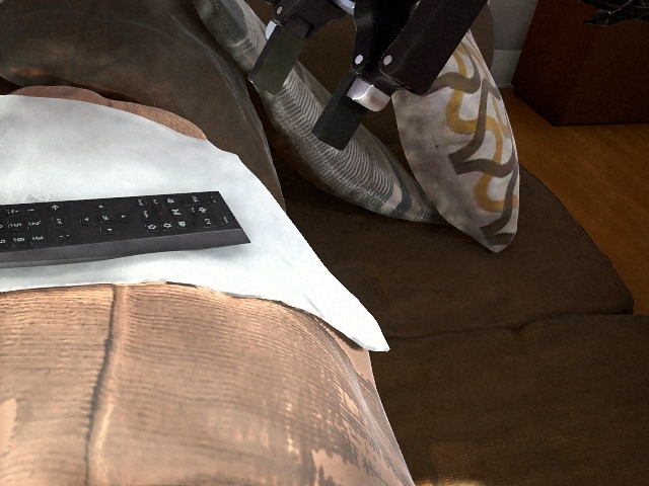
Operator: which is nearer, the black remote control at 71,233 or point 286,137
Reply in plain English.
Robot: Looks like the black remote control at 71,233.
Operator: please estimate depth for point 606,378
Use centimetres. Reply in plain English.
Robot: About 80.5 cm.
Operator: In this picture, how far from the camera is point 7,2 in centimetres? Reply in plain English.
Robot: 61.2 cm from the camera.
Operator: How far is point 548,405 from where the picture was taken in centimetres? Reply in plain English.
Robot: 76.2 cm or so.
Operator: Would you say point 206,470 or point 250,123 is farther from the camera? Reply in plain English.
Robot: Point 250,123 is the farther one.
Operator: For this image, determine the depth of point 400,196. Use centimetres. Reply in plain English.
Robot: 100.0 cm.
